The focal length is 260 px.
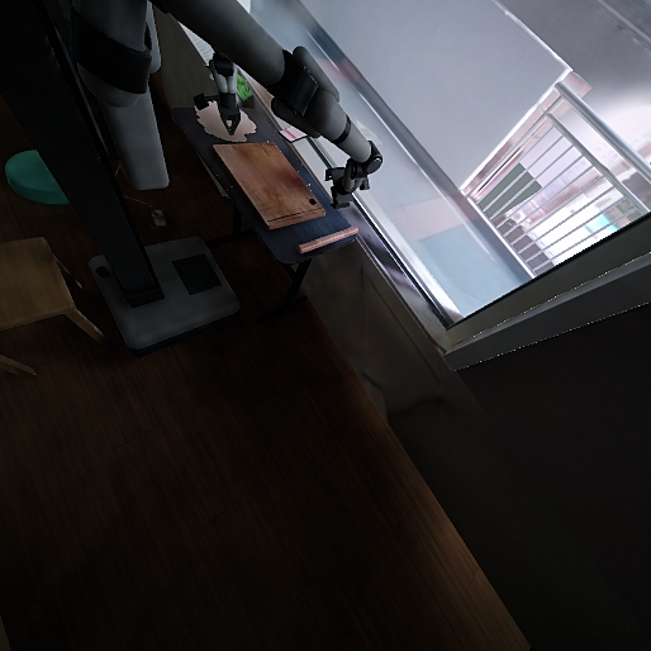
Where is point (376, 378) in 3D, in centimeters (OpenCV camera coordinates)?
(29.3, 28.0, 140.6)

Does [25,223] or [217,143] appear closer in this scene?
[217,143]

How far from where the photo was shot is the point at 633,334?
1.665ft

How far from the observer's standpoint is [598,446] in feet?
2.147

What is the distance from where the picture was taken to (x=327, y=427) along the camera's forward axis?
4.587 feet

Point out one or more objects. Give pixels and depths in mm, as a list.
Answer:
- wooden cutting board [290,194]: 1001 mm

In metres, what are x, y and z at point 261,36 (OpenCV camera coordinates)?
(-0.100, -0.470, 0.410)

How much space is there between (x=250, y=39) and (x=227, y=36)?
0.034 metres

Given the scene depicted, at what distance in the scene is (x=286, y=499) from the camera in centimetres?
122.3

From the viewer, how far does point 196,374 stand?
131.9 cm

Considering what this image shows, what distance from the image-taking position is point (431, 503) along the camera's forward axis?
1400 mm

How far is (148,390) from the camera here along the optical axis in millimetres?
1237

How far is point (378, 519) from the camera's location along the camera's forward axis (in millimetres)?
1296

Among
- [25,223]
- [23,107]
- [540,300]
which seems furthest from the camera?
[25,223]

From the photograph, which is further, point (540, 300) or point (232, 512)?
point (232, 512)

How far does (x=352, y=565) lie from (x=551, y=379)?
116.6cm

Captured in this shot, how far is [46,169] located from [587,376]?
242.1cm

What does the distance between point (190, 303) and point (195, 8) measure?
1033 mm
